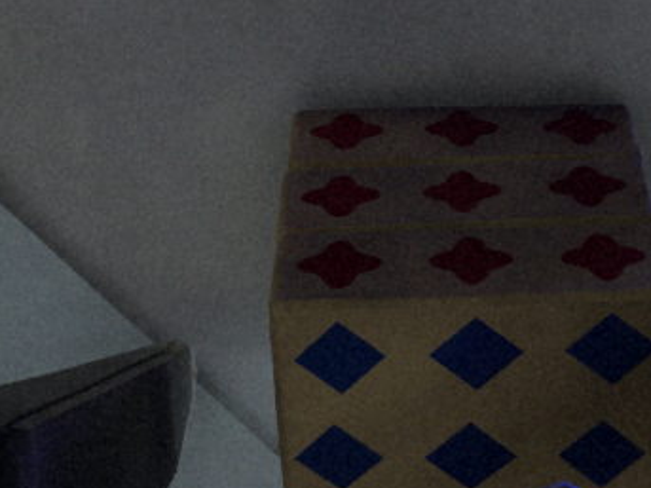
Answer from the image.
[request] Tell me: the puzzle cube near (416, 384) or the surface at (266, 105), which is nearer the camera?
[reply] puzzle cube near (416, 384)
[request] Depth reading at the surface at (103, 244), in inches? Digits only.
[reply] 10.3
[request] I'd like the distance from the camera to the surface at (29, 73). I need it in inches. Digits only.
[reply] 9.6
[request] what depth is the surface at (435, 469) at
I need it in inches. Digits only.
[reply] 8.3
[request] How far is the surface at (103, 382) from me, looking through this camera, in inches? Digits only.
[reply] 7.4
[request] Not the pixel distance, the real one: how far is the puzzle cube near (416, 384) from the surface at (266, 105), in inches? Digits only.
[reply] 2.6
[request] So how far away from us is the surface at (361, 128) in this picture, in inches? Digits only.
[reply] 9.2
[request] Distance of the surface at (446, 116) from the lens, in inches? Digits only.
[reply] 9.3
